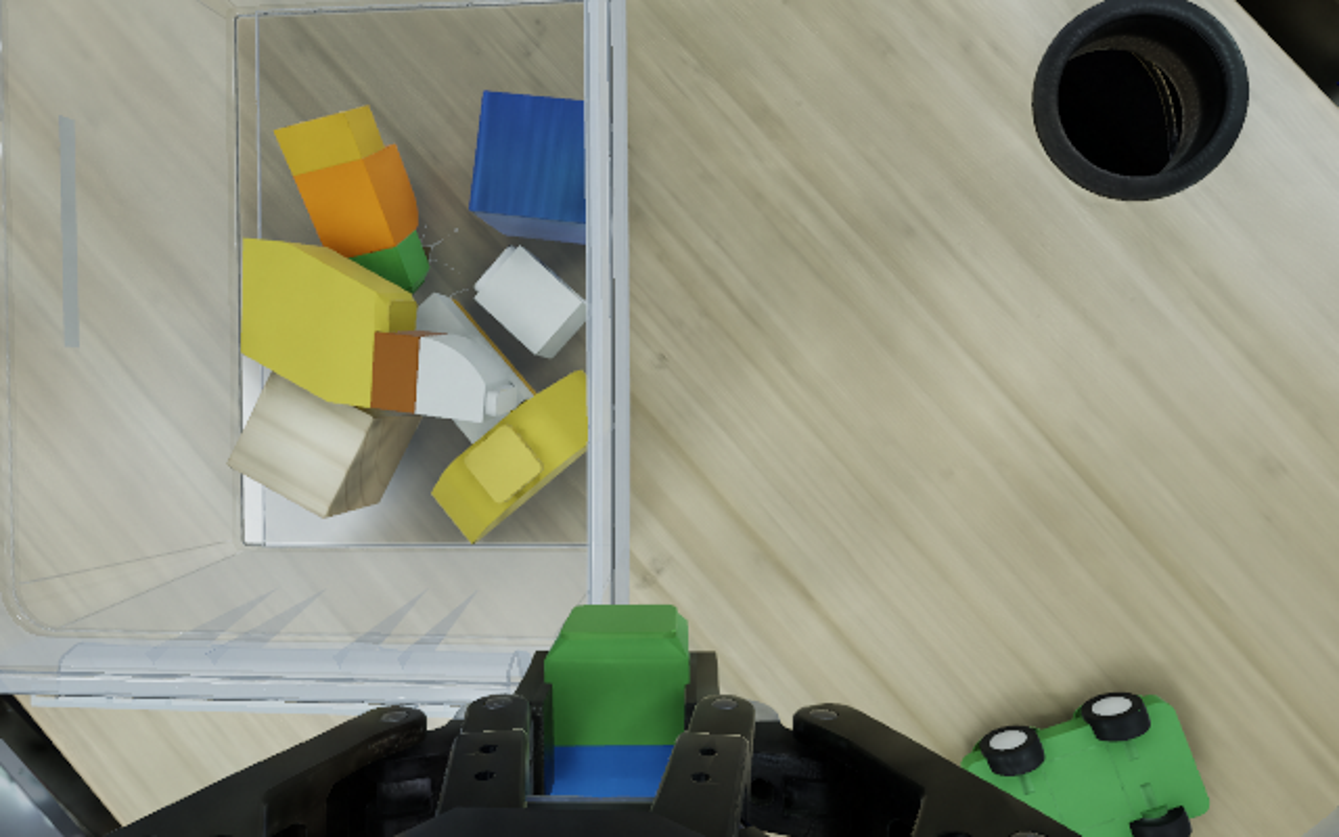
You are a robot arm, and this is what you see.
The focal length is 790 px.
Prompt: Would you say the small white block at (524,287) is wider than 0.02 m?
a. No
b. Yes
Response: b

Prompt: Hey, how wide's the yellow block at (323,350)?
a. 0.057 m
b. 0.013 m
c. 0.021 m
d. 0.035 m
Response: a

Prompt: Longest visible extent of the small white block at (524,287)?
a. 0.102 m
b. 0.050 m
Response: b

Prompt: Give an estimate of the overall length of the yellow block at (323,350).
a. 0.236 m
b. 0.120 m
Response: b

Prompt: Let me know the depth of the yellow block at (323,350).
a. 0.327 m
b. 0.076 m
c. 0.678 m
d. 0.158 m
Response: a

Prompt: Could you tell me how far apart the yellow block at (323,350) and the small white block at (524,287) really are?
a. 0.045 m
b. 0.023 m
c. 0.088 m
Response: c

